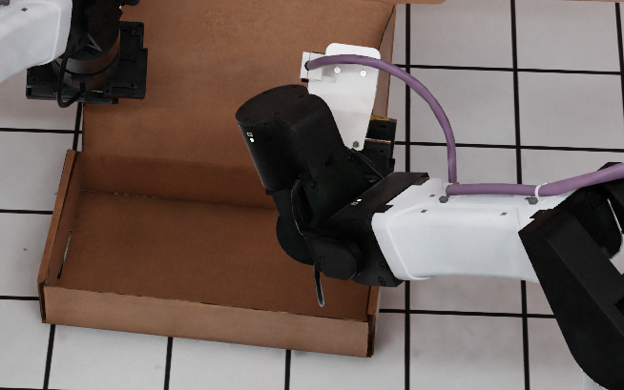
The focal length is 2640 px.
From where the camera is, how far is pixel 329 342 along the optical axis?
2.20 meters

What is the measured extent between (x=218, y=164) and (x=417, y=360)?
24.9 cm

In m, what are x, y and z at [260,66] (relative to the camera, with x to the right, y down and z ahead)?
(-0.044, -0.110, 2.254)

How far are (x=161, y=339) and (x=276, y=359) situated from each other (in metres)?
0.10

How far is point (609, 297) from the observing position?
1.69 meters

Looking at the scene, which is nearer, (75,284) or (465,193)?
(465,193)

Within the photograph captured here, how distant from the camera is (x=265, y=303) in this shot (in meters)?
2.25

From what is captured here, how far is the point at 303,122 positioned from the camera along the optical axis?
1895mm

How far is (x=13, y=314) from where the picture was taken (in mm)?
2236

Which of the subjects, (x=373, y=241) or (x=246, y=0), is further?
(x=246, y=0)

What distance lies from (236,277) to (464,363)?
8.39 inches

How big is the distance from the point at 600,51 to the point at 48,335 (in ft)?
1.99

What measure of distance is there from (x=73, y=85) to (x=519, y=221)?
0.54 m

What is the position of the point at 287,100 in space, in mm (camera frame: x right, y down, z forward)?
(-18, -69, 1920)

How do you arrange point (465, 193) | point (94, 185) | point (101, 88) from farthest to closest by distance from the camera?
point (94, 185) → point (101, 88) → point (465, 193)

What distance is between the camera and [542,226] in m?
1.69

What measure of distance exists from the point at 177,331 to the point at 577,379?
336mm

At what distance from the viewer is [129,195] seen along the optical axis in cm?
233.1

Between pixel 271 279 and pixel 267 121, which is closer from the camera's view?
pixel 267 121

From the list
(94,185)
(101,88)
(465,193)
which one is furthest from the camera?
(94,185)

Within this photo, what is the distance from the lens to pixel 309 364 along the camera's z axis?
2204mm

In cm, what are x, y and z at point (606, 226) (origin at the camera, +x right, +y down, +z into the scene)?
(19.5, 2.1, 175.0)

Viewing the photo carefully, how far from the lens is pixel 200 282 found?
2.26m
